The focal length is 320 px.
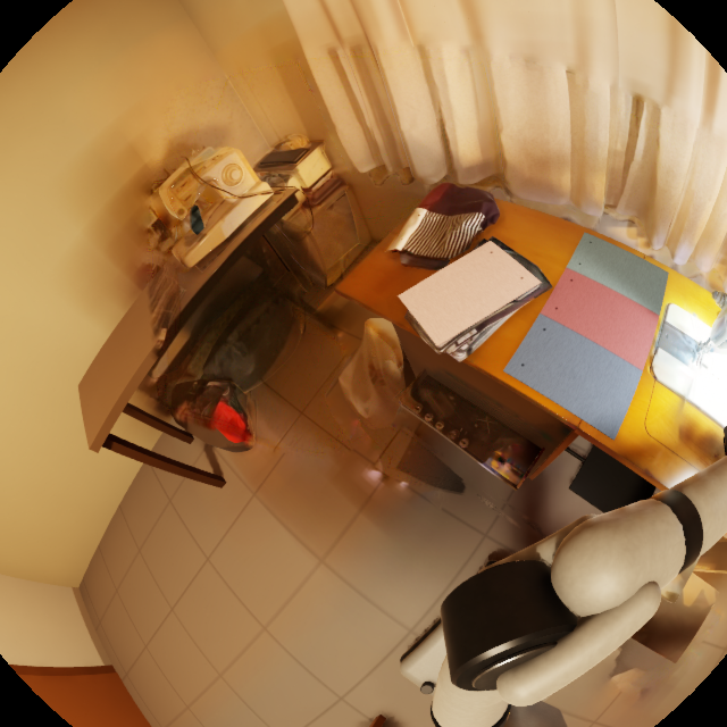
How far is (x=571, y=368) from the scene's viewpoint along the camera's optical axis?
1.398ft

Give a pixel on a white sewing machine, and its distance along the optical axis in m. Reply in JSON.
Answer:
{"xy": [195, 242], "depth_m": 0.876}

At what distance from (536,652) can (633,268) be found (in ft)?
2.16

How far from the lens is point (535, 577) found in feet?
0.48

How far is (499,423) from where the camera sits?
2.357 ft

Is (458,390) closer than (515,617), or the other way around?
(515,617)

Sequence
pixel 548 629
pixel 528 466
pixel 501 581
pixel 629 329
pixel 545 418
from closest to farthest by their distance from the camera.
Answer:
pixel 548 629 < pixel 501 581 < pixel 629 329 < pixel 545 418 < pixel 528 466

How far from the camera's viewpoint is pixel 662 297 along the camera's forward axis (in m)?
0.41

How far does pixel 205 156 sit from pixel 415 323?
90.7cm

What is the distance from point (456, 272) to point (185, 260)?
81.3cm

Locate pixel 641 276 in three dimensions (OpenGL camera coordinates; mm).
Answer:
(540, 169, -442)

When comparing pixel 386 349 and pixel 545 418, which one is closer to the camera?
pixel 545 418

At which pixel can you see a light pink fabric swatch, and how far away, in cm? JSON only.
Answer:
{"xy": [433, 302], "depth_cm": 54.2}

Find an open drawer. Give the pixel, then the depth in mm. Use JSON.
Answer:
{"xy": [515, 452], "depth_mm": 673}

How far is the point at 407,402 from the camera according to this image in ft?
2.72

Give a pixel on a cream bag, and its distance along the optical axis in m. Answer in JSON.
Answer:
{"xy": [370, 399], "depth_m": 0.881}

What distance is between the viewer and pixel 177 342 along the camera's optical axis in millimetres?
1435

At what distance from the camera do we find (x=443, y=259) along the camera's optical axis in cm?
61.9

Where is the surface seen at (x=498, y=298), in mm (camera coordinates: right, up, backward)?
(227, 110, -502)

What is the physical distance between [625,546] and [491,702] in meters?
0.16

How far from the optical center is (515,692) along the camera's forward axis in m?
0.09
